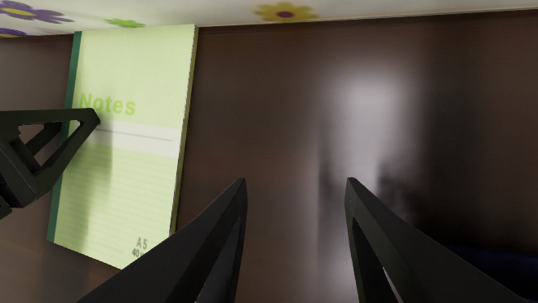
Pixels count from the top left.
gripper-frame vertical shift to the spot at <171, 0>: Up 5.9 cm.
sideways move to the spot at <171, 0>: Left 7.9 cm.
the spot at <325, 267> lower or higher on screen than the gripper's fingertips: Lower.
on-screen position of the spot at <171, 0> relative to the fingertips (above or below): Above.
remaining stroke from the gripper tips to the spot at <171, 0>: 11.0 cm.
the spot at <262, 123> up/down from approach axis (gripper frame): Down 2.5 cm.
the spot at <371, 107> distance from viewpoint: 17.9 cm.
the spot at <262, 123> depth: 20.5 cm.
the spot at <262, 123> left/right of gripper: Left.
